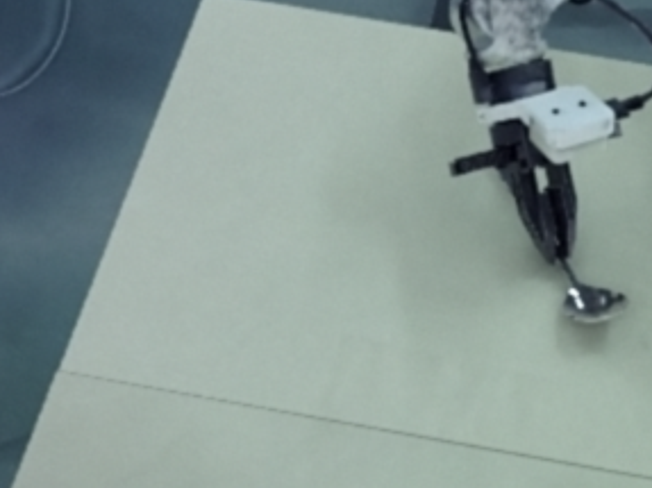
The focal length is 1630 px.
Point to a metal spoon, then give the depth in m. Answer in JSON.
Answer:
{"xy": [600, 303], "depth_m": 1.137}

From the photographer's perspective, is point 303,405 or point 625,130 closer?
point 303,405

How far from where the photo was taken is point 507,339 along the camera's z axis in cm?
112.3

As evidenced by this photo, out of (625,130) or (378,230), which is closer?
(378,230)

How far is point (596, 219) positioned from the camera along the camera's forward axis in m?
1.20

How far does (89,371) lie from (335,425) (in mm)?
169

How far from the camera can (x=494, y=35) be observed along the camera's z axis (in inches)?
44.03

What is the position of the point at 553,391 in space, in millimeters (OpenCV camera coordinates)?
(153, 99, 1095)

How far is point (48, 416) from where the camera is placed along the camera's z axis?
106.9 cm

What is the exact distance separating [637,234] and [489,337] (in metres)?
0.15

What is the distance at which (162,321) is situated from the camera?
1124 millimetres

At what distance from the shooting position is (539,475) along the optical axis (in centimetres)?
105.0

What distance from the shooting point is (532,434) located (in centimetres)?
107.1

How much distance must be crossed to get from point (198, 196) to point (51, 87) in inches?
49.00

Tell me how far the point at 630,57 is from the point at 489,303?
4.642 feet

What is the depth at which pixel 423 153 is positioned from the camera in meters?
1.24

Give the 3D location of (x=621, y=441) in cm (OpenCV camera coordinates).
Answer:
(19.5, 13.0, 106.9)
